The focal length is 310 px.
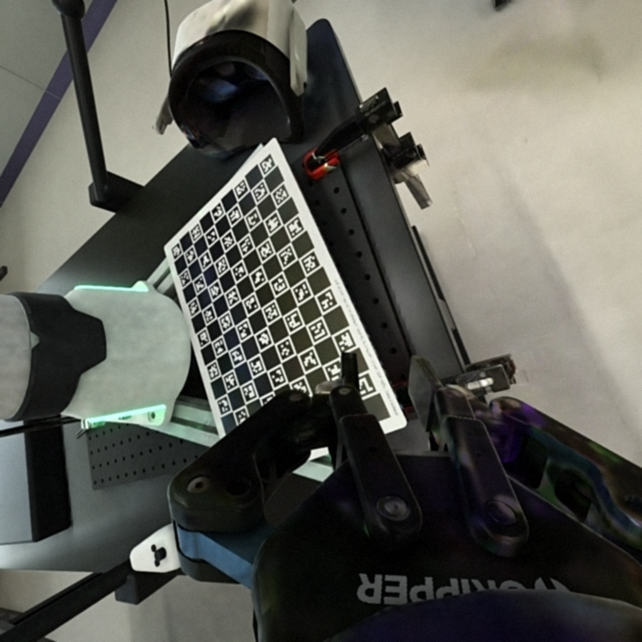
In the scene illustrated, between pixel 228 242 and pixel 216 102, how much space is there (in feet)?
0.705

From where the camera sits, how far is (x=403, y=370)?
0.287m

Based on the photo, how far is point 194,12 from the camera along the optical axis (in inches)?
13.27

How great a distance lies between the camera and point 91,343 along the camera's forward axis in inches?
11.40

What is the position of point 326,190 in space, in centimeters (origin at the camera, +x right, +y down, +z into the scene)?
(0.6, -14.0, 33.7)

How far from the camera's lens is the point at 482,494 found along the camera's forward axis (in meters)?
0.073

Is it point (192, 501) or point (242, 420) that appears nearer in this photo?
point (192, 501)

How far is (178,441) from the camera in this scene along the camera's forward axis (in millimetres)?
440

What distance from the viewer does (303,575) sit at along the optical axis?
0.203 feet

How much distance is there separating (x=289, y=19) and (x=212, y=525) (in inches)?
16.91

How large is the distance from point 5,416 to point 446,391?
0.348 meters

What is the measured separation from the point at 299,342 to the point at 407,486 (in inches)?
8.64

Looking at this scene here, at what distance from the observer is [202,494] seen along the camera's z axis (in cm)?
7.6

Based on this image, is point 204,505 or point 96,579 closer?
point 204,505

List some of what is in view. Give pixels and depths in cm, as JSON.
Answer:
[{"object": "vr headset", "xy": [224, 115], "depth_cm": 41.5}]

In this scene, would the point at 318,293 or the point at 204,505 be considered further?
the point at 318,293

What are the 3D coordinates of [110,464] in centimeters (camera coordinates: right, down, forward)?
(-35.3, 24.1, 52.6)

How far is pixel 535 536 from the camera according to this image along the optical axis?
0.231 ft
